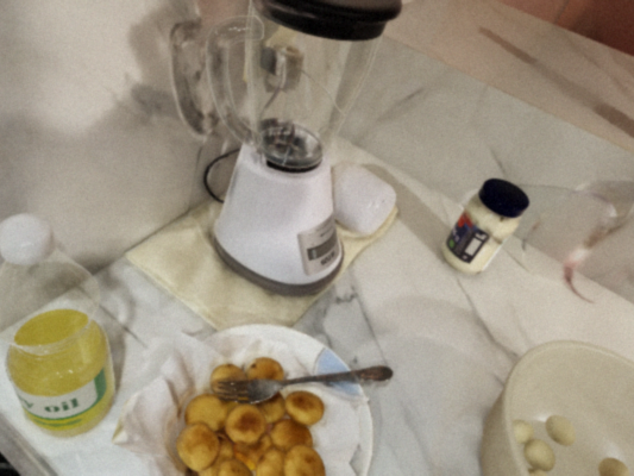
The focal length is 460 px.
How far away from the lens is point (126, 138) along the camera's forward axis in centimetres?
48.6

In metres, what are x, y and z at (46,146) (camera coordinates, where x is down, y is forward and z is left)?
(-0.083, 0.409, 0.246)

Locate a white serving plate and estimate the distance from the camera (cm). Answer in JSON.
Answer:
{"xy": [299, 343], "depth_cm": 52.0}

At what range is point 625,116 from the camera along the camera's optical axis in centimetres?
75.7

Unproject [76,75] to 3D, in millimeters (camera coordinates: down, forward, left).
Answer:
(-143, 396, 212)

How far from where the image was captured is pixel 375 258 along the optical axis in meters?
0.702

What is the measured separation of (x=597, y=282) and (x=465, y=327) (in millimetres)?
299

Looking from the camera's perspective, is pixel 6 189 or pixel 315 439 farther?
pixel 315 439

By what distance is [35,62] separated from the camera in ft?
1.176

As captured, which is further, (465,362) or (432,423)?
(465,362)

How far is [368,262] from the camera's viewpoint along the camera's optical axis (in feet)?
2.273

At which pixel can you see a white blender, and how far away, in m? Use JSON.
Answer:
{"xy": [281, 243], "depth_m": 0.571}

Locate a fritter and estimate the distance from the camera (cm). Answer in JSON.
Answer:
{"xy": [296, 401], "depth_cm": 48.6}

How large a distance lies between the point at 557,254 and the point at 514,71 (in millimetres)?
315

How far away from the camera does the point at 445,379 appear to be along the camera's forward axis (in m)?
0.580

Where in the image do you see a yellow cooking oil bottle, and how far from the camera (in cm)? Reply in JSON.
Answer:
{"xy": [66, 376], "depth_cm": 35.6}

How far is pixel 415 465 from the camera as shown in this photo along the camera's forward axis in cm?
49.4

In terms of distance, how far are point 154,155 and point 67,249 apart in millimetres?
144

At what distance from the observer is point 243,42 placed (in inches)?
22.20

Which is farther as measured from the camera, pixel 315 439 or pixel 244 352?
pixel 244 352

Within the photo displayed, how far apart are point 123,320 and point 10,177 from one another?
20.5cm
